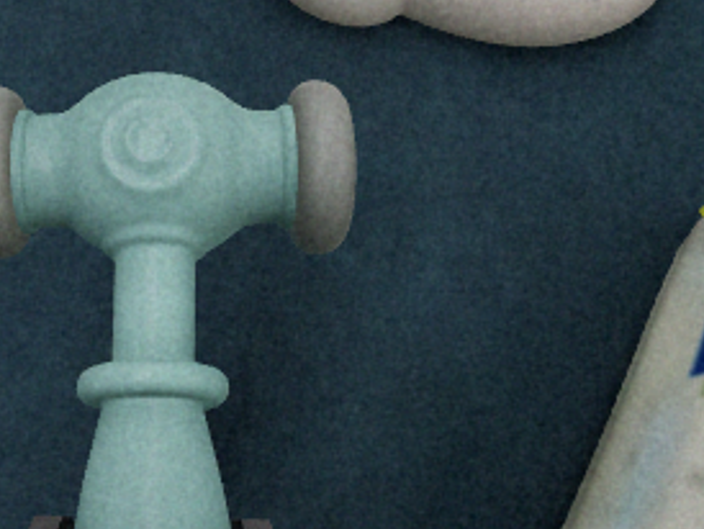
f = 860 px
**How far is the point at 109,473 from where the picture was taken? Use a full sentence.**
Looking through the camera, the point at 109,473 is about 13.1 centimetres away.

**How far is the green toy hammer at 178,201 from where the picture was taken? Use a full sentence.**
Looking through the camera, the green toy hammer at 178,201 is about 14.5 centimetres away.

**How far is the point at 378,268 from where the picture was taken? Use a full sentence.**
Looking through the camera, the point at 378,268 is about 27.1 centimetres away.

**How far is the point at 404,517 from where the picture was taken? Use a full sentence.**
Looking through the camera, the point at 404,517 is about 24.7 centimetres away.

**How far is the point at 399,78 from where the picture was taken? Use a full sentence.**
Looking through the camera, the point at 399,78 is about 29.8 centimetres away.

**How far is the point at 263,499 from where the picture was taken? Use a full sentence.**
Looking through the camera, the point at 263,499 is about 23.9 centimetres away.

